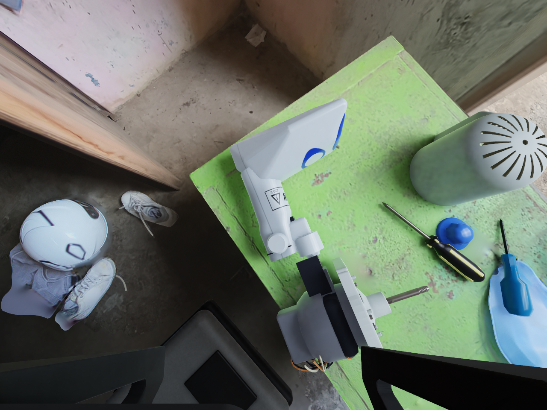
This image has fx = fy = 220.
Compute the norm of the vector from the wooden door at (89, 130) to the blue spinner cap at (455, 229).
My estimate is 90.8 cm.
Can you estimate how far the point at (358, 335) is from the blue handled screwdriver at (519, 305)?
The distance is about 27.0 cm.
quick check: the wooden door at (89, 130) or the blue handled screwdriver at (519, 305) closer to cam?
The blue handled screwdriver is closer to the camera.
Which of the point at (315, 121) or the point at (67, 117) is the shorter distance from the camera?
Pretty sure it's the point at (315, 121).
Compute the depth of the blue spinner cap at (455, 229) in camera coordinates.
The blue spinner cap at (455, 229) sits about 35.3 cm away.
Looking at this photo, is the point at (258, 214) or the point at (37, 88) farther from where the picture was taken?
The farther one is the point at (37, 88).
